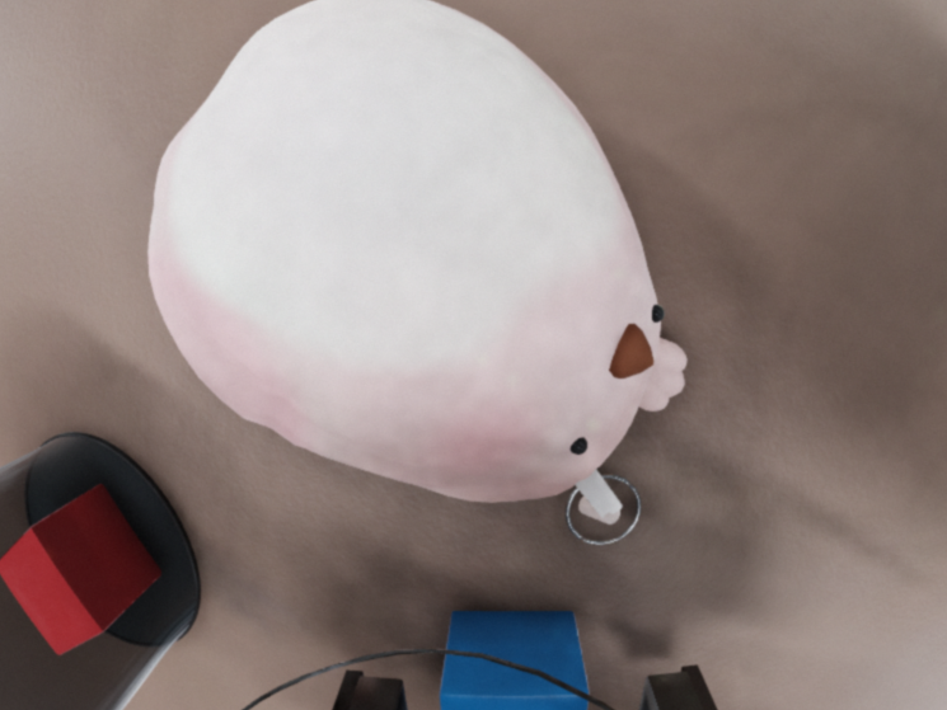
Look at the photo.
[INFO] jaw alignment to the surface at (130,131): left by 11 cm / up by 16 cm
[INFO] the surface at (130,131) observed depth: 11 cm
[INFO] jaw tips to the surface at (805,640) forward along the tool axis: 1 cm
